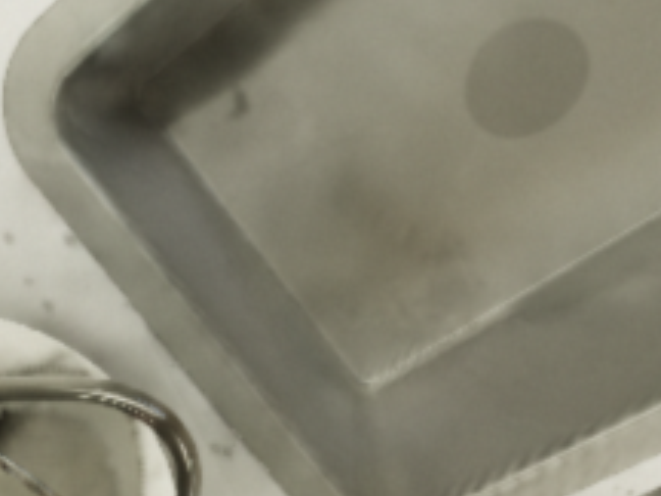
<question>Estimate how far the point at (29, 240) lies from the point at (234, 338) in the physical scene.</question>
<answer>Roughly 6.5cm</answer>
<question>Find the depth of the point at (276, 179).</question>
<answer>Roughly 23.0cm</answer>
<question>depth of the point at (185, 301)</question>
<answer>Roughly 16.9cm</answer>
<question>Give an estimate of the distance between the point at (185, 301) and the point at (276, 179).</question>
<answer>Roughly 7.5cm</answer>
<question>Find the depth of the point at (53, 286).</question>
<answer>Roughly 16.7cm</answer>
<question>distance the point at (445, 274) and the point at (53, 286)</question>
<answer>Roughly 14.0cm</answer>
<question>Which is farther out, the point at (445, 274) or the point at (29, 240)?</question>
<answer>The point at (445, 274)</answer>
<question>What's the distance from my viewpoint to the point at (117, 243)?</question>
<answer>Roughly 16.3cm</answer>
